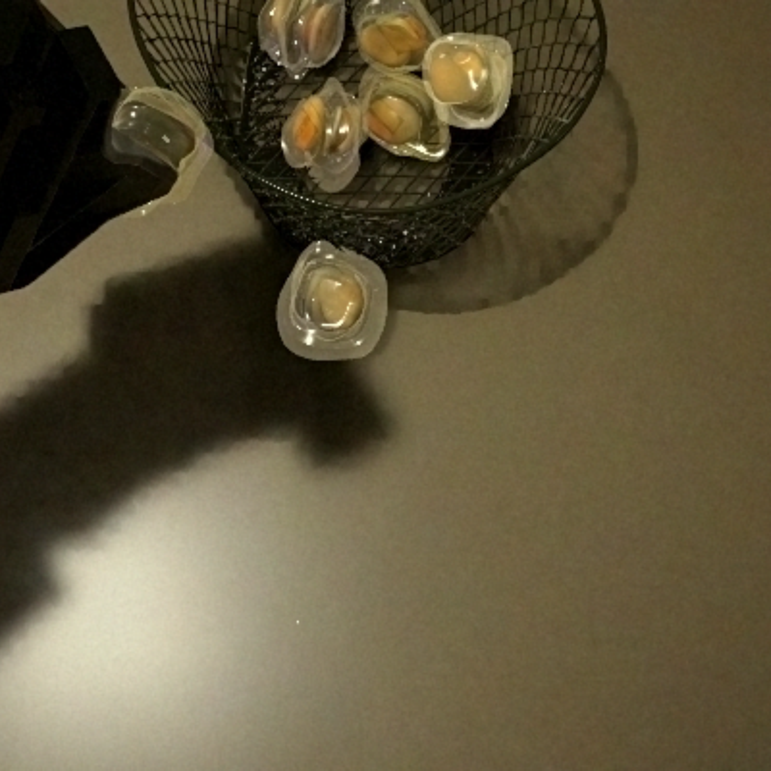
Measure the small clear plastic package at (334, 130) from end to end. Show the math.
True size ≈ 4.1 cm
Opposite edges: (298, 167), (361, 104)
Size in the image = sqrt((361 - 298)^2 + (167 - 104)^2) = 89 px
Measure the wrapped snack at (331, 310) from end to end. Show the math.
True size ≈ 5.3 cm
Opposite edges: (315, 360), (352, 250)
Size in the image = sqrt((352 - 315)^2 + (360 - 250)^2) = 116 px
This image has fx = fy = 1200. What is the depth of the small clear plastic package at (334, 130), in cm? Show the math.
Depth = focal length * true size / size in the image = 1200 * 4.1 / 89 = 55.3 cm
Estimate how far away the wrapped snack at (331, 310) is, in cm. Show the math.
Depth = focal length * true size / size in the image = 1200 * 5.3 / 116 = 54.8 cm
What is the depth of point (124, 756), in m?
0.506
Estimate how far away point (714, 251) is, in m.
0.559
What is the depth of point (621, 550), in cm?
52.2
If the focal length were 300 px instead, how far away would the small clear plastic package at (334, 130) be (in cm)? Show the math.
Depth = focal length * true size / size in the image = 300 * 4.1 / 89 = 13.8 cm
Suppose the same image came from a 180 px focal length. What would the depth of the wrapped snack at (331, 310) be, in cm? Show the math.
Depth = focal length * true size / size in the image = 180 * 5.3 / 116 = 8.2 cm
